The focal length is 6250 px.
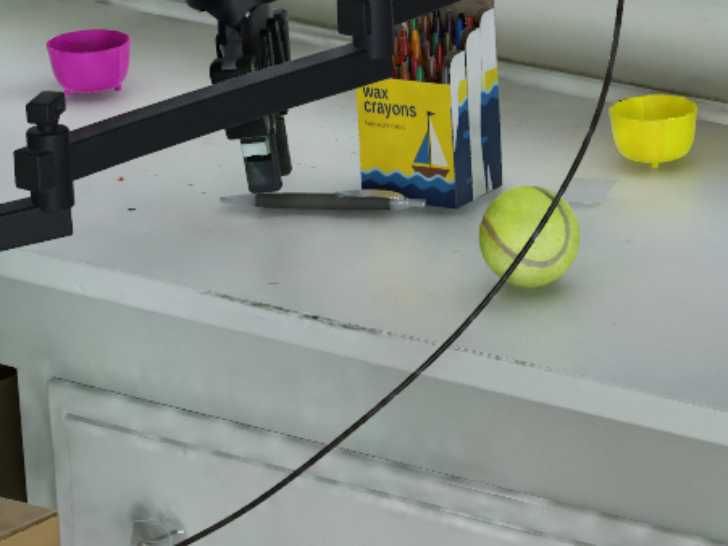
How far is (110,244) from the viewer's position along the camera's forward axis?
4011 millimetres

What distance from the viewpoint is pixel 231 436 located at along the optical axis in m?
3.956

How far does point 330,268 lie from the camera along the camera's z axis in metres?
3.939

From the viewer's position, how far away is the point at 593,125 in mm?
3699

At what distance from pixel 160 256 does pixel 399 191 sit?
0.173 metres

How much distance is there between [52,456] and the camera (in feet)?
13.399

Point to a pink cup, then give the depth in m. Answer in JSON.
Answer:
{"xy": [71, 63], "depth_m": 4.309}

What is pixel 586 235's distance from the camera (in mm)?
3974

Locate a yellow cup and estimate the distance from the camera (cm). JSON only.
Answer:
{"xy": [641, 139], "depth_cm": 408.4}

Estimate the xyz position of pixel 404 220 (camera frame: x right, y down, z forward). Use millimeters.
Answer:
(26, -34, 4024)

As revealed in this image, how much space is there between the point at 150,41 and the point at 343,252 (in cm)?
52.1

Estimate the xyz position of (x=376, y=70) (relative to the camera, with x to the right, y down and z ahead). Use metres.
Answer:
(0.007, -0.114, 3.514)

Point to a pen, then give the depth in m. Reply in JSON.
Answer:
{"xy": [267, 201], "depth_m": 4.055}

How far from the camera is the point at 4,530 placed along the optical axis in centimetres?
369.4

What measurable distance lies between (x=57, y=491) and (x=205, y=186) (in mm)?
224

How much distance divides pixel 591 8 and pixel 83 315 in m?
0.451

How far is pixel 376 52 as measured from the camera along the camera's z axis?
350.6 centimetres
